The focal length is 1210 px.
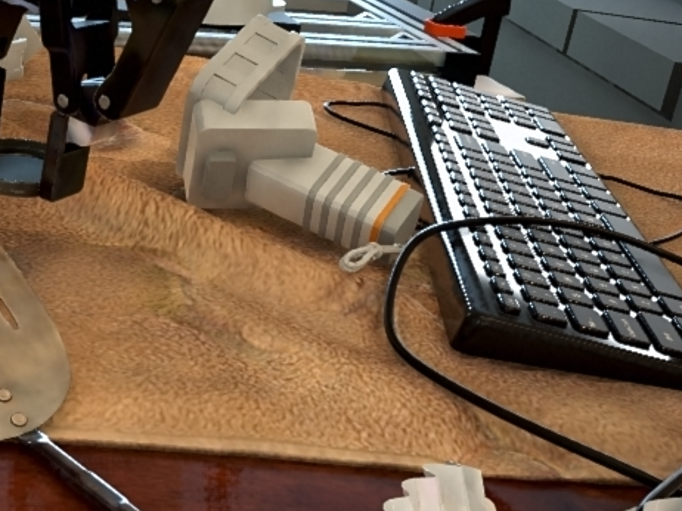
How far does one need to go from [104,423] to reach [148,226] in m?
0.157

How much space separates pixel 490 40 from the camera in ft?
3.988

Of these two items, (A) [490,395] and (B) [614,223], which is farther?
(B) [614,223]

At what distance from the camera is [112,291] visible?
51.3 centimetres

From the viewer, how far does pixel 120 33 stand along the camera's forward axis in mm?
973

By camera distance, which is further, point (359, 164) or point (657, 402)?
point (359, 164)

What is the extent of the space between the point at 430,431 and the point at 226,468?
0.083 metres

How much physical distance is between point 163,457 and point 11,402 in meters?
0.056

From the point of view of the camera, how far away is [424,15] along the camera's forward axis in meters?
1.283

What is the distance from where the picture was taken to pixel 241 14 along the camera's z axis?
1037 mm

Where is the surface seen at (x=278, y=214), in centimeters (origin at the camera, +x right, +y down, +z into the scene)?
(-3.2, -2.1, 61.3)

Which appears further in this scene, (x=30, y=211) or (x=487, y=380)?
(x=30, y=211)

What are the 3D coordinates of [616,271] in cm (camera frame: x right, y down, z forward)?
(13.7, 0.8, 61.1)

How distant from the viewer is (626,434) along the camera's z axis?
1.579 feet

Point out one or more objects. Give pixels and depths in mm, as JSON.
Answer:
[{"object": "metal spatula", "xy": [21, 383], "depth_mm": 419}]

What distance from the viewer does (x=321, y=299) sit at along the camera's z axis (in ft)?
1.765

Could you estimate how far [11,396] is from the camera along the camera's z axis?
41.3cm

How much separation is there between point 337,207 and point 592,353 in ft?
0.472
